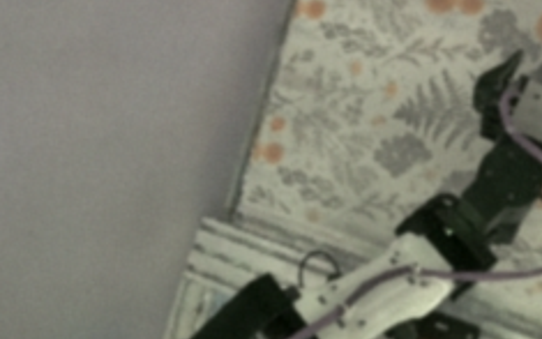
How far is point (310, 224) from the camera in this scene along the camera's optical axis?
2.898 feet

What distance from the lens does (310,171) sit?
88.8 centimetres

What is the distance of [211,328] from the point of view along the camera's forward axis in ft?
1.53

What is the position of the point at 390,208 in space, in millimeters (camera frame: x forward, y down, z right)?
(831, 49, 152)

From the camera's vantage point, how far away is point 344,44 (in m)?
0.88

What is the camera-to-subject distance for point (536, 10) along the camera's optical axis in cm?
75.8

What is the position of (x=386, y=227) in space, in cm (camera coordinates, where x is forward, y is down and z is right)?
(83.3, 7.2, 14.6)

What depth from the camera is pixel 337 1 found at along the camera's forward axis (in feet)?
2.90

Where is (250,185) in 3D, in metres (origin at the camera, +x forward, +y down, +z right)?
(0.931, 0.021, -0.026)

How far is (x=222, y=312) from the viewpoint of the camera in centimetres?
46.4

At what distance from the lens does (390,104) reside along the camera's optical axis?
84.0cm

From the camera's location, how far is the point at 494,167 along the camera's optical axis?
550mm
